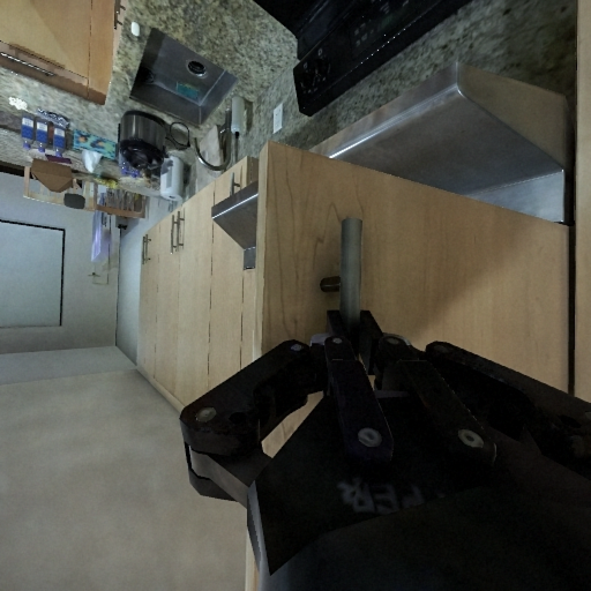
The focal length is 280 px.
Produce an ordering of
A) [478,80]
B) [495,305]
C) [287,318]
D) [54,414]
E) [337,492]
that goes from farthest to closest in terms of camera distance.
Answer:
[54,414] > [478,80] > [495,305] > [287,318] > [337,492]

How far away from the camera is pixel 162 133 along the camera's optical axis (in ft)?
5.46

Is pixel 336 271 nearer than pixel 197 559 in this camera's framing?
Yes

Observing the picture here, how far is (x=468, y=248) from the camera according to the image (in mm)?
251

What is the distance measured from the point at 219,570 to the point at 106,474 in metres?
0.52

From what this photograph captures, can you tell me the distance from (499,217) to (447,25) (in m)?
0.80

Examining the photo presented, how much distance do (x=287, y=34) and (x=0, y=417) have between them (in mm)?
2057

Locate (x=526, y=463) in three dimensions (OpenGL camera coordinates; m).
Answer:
(0.058, -0.042, -0.069)

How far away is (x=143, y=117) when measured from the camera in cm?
157.3

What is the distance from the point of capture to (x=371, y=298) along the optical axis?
0.669 ft

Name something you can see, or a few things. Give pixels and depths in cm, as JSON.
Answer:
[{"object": "pressure cooker", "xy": [147, 143], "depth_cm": 159.1}]

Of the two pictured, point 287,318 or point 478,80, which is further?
point 478,80

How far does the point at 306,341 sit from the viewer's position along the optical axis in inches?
7.13

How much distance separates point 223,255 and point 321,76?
2.296 feet

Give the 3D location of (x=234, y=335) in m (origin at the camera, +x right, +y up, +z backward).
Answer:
(-0.206, -0.136, -0.937)

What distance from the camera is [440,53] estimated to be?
2.416 feet

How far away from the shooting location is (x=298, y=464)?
0.225 ft

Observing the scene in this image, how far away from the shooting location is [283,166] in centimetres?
17.6
